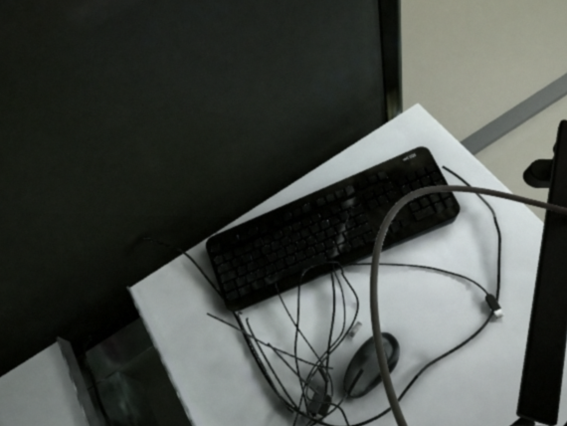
Prompt: Tell which is farther away: the spot at pixel [494, 347] or the spot at pixel [1, 38].
Response: The spot at pixel [494, 347]

Prompt: What's the depth of the spot at pixel [334, 98] in this frame? [inches]
Response: 40.5in

Prompt: What's the extra depth of the spot at pixel [98, 397] beyond the spot at pixel [555, 413]? [inches]
Response: 26.7in

Prompt: What distance is the spot at pixel [235, 305] from the camera at? [inches]
Response: 36.7in

